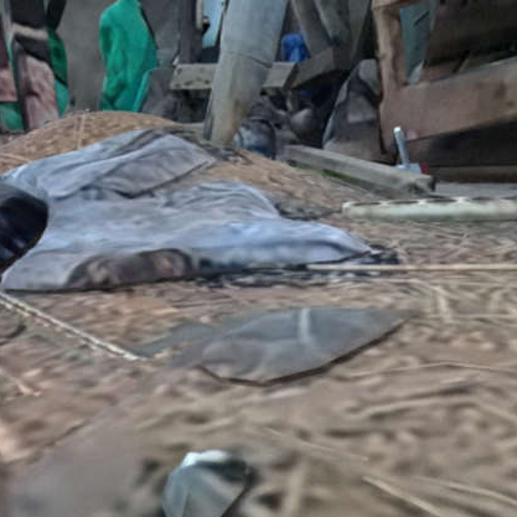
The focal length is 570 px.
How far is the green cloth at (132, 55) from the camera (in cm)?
120.3
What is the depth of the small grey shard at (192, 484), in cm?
18.4
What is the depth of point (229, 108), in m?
0.809
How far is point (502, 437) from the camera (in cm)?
22.2
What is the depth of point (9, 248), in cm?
50.5
